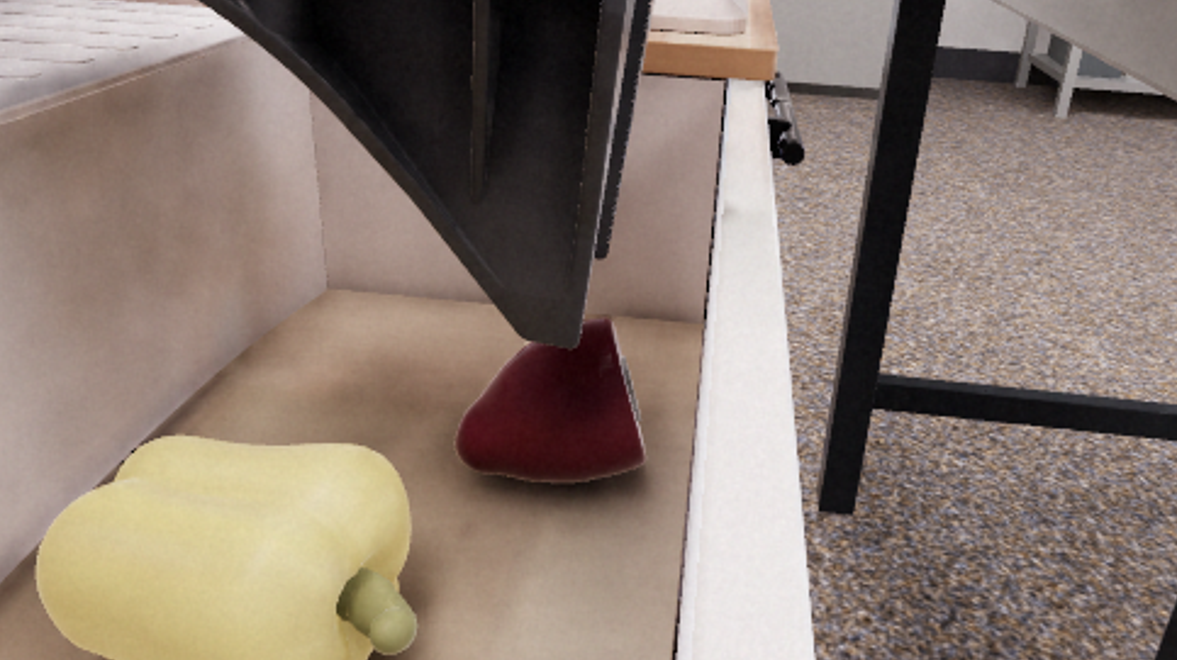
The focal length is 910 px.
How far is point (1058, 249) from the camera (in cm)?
160.8
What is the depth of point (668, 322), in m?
0.340
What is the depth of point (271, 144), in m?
0.298
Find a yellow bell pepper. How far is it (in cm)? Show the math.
Pixel: (264, 566)
Edges: (36, 568), (399, 585)
Apparent size = √((399 − 36)² + (585 − 568)²) = 363 px
Real size ≈ 6.2 cm
Distance = focal length × real size / apparent size = 910 × 6.2 / 363 = 15.5 cm
